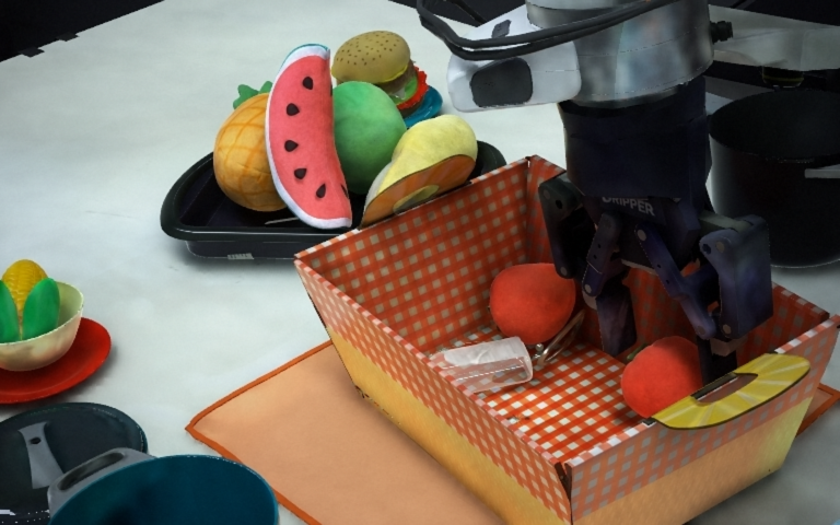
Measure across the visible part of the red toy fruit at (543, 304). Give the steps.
Physical span ≈ 5.2 cm
Edge pixels: (489, 304), (574, 304)
Span in pixels = 574 − 489 = 85 px
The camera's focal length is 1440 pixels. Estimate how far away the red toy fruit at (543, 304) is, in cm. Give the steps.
Depth = focal length × physical span / span in pixels = 1440 × 5.2 / 85 = 88.1 cm
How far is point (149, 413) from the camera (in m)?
0.898
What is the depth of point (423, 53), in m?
1.345
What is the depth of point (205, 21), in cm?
148.4
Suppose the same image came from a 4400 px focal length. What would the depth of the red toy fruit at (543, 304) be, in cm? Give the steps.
Depth = focal length × physical span / span in pixels = 4400 × 5.2 / 85 = 269.2 cm
